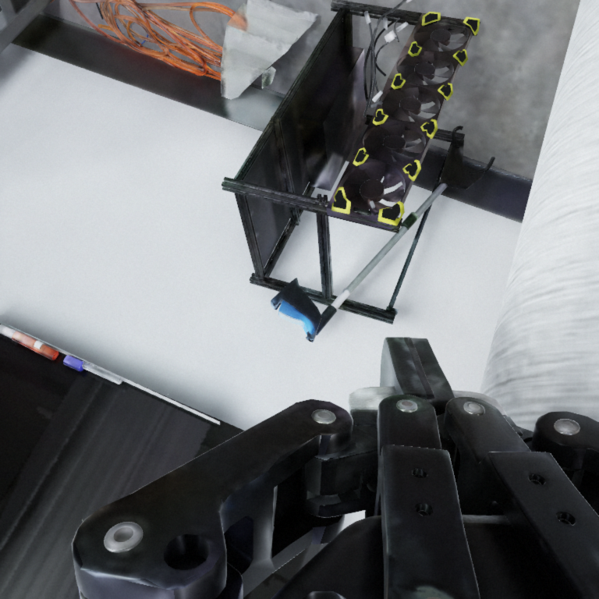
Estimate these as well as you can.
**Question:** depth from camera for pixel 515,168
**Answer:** 1.69 m.

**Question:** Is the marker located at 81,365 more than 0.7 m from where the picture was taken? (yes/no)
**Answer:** Yes.

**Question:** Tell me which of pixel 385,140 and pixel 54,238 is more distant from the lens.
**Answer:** Pixel 54,238.

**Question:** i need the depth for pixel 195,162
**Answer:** 1.67 m.

